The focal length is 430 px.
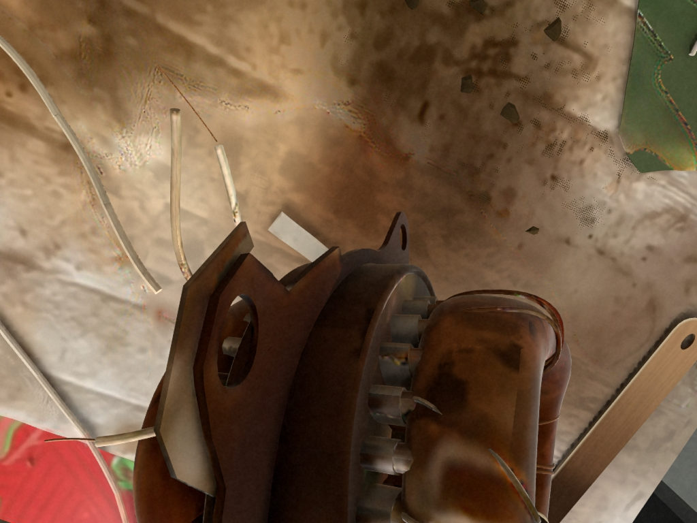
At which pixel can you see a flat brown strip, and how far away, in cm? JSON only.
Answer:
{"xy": [665, 372], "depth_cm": 21.9}

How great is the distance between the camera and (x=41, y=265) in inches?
7.40

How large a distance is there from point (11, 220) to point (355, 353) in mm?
181

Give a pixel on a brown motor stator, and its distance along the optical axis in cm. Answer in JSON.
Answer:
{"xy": [300, 428], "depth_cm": 7.4}

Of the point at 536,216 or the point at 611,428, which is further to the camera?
the point at 611,428

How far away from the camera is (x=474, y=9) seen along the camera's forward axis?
0.178 meters

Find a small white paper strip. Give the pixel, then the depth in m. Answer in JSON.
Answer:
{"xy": [303, 243], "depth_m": 0.192}

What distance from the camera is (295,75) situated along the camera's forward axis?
0.178 m

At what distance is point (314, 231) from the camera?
0.634ft

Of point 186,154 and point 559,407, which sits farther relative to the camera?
point 186,154

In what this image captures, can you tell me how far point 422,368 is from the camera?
84 mm

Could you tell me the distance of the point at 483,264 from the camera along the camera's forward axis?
0.202m

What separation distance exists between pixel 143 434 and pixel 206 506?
0.023 meters

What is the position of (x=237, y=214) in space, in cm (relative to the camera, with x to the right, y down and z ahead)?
(-3.9, -1.7, 15.1)

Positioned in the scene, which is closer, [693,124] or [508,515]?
[508,515]

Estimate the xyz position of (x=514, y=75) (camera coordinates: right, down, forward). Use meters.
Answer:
(0.072, -0.080, 0.185)

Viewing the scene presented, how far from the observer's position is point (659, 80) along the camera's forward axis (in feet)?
0.613

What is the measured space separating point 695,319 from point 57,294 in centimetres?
30.3

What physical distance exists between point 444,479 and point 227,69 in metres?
0.169

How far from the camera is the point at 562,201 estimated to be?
0.198 metres
